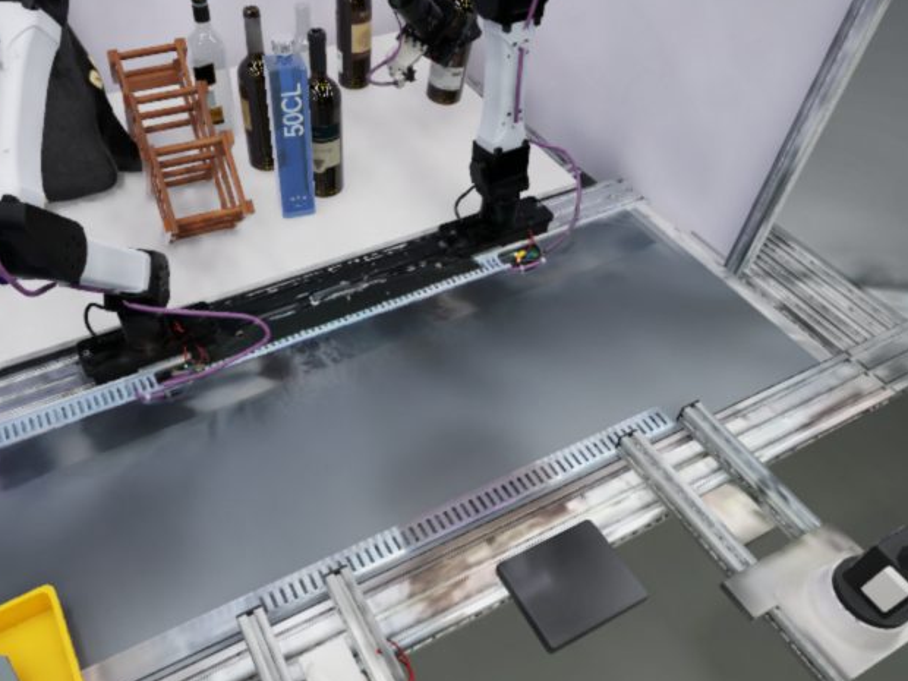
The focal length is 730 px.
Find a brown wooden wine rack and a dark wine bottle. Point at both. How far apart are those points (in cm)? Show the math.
Brown wooden wine rack: pixel (235, 211), depth ≈ 106.3 cm
Dark wine bottle: pixel (356, 27), depth ≈ 149.5 cm
Gap in the image plane ≈ 49.2 cm
Depth gap = 149.5 − 106.3 = 43.2 cm
Distance = √(gap in the image plane² + depth gap²) = √(49.2² + 43.2²) = 65.5 cm
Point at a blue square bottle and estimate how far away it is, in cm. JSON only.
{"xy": [284, 76], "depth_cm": 110.9}
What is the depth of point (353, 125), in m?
1.511
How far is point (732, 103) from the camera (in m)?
1.134
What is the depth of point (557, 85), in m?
1.488
